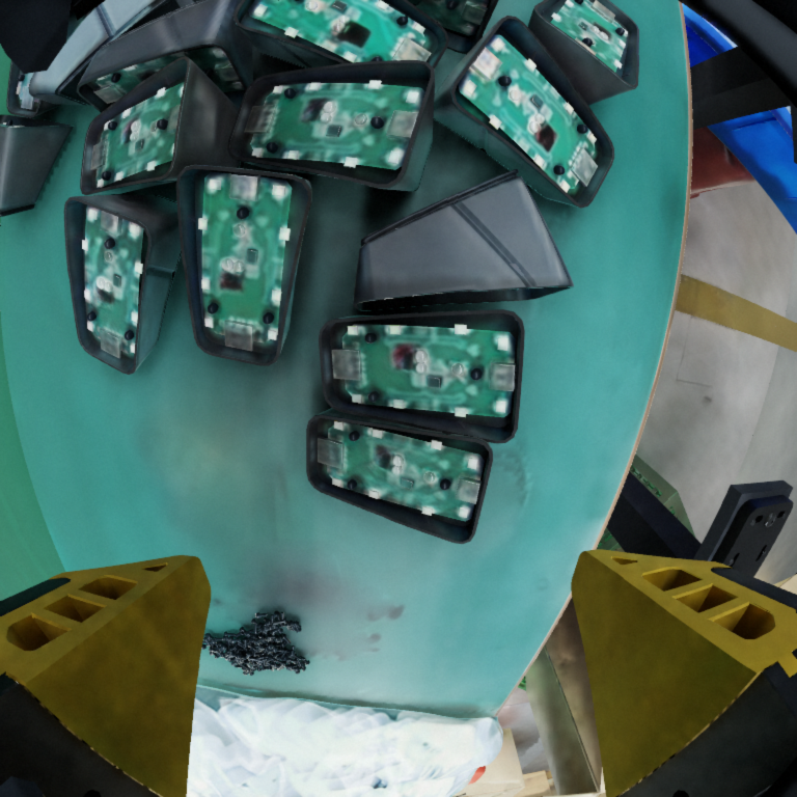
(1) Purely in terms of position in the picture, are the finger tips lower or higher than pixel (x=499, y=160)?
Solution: lower
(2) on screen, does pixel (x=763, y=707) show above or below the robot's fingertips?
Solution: below
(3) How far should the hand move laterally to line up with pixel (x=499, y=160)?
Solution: right by 4 cm
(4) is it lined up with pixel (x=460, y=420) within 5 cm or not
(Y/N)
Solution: Y
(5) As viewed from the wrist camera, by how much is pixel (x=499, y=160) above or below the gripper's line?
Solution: up by 11 cm
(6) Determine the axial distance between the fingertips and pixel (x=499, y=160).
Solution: 8 cm
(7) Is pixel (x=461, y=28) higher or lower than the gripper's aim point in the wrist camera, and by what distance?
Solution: up by 17 cm
